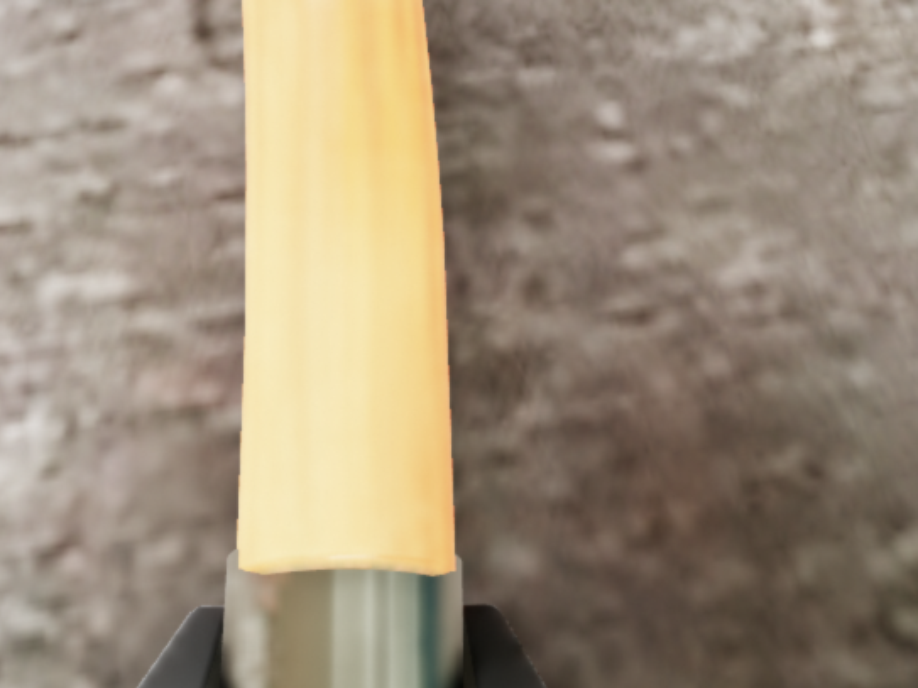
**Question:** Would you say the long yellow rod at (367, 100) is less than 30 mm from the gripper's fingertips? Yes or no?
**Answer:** no

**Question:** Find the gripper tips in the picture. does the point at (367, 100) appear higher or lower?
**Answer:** higher

